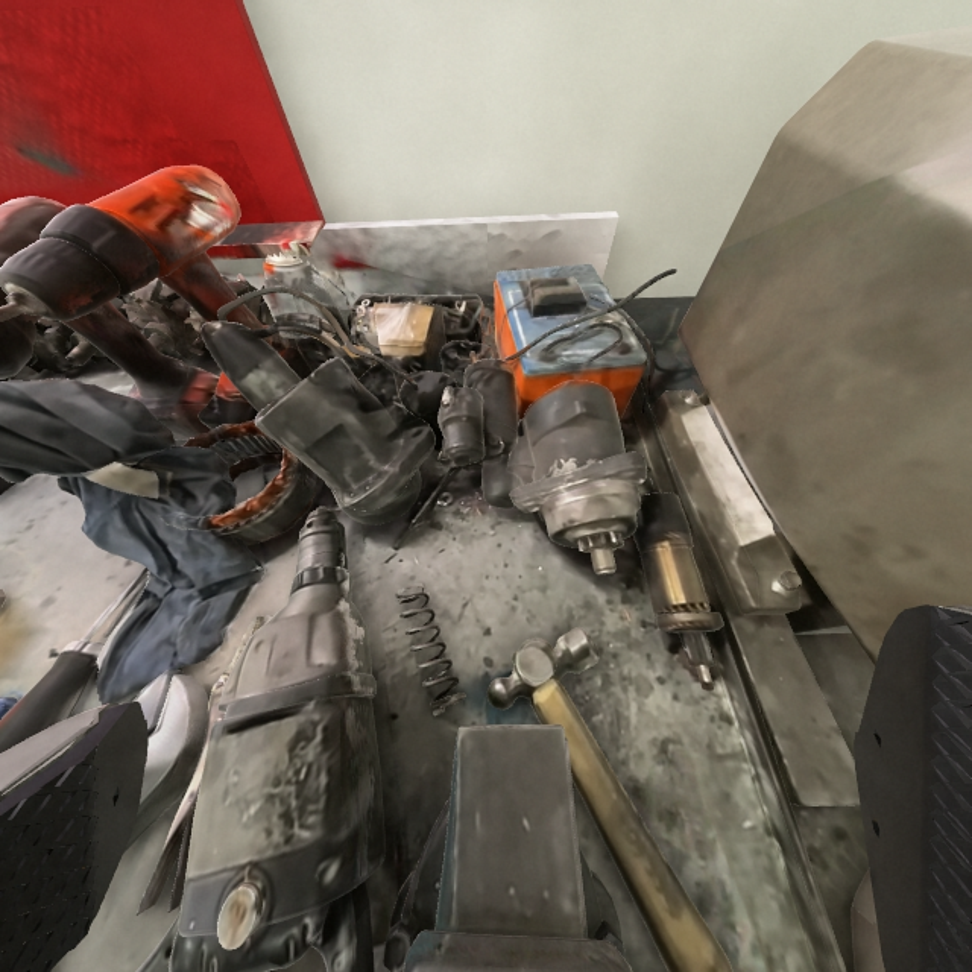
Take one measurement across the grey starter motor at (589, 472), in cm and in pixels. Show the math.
Physical size ≈ 13.4 cm
Opposite edges: (518, 427), (640, 505)
Size in the image = sqrt((640 - 518)^2 + (505 - 427)^2) = 145 px
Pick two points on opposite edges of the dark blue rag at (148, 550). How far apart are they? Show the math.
Physical size ≈ 23.2 cm
Opposite edges: (74, 379), (198, 662)
Size in the image = sqrt((198 - 74)^2 + (662 - 379)^2) = 309 px
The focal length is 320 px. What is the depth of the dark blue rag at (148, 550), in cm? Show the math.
Distance = focal length * physical size / size in the image = 320 * 23.2 / 309 = 24.0 cm
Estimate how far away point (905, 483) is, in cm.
15.6
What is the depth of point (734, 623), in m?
0.266
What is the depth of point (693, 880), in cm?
20.3
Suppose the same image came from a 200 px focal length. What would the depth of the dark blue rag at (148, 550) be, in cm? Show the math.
Distance = focal length * physical size / size in the image = 200 * 23.2 / 309 = 15.0 cm
